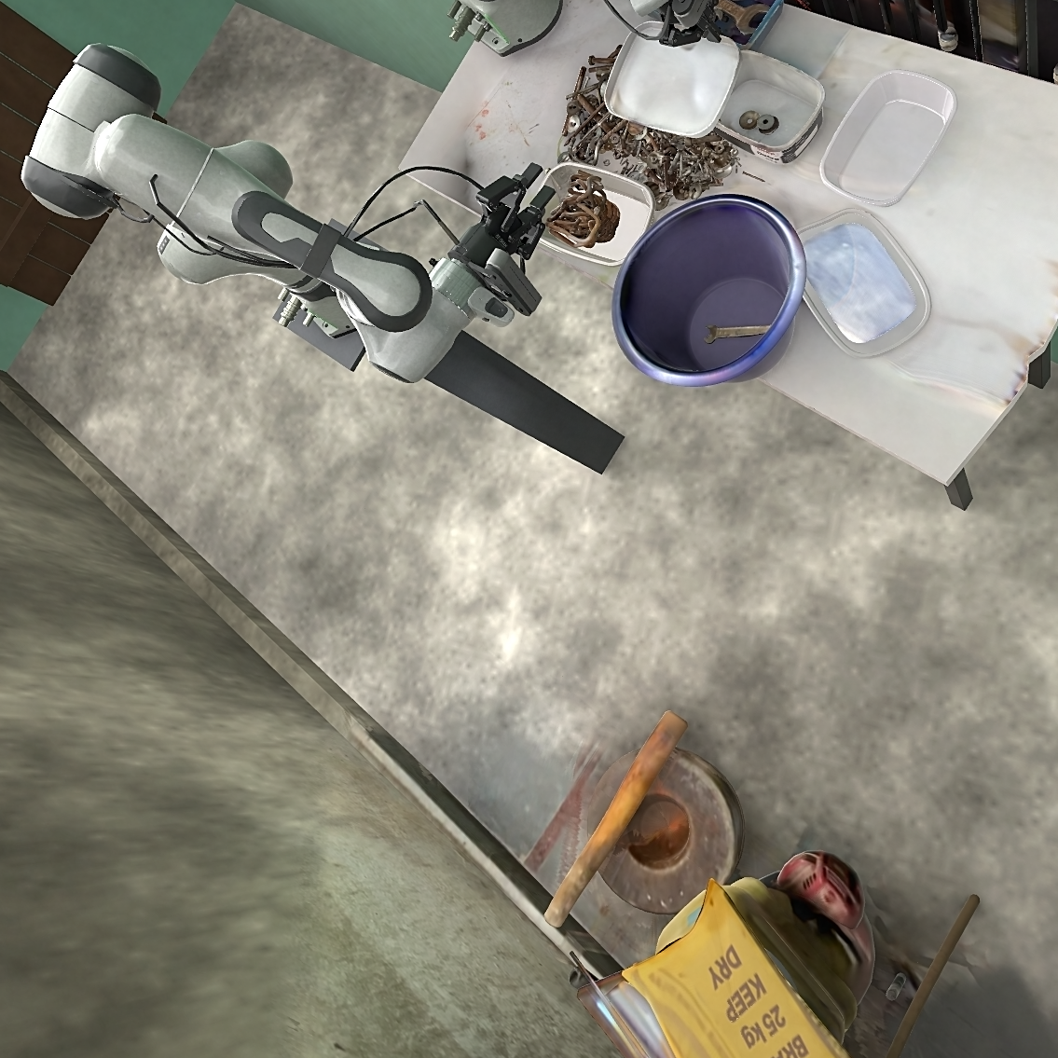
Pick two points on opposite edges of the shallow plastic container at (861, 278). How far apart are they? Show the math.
Physical size ~ 15.8 cm
Endpoints: (812, 312), (904, 251)
Size in pixels = sqrt((904 - 812)**2 + (312 - 251)**2) = 110 px
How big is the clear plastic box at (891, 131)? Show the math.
Physical size ~ 21.4 cm
Endpoints: (851, 200), (926, 74)
Size in pixels = sqrt((926 - 851)**2 + (200 - 74)**2) = 147 px
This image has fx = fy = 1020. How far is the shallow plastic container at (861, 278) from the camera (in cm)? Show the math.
Depth = focal length * physical size / size in pixels = 1020 * 15.8 / 110 = 146.5 cm
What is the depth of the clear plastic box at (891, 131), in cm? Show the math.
Depth = focal length * physical size / size in pixels = 1020 * 21.4 / 147 = 148.5 cm
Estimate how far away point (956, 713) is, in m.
2.456
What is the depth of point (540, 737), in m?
2.880
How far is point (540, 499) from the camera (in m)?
3.064
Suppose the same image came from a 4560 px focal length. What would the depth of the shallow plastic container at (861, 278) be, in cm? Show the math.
Depth = focal length * physical size / size in pixels = 4560 * 15.8 / 110 = 655.0 cm
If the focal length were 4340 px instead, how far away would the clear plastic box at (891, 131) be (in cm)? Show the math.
Depth = focal length * physical size / size in pixels = 4340 * 21.4 / 147 = 631.8 cm
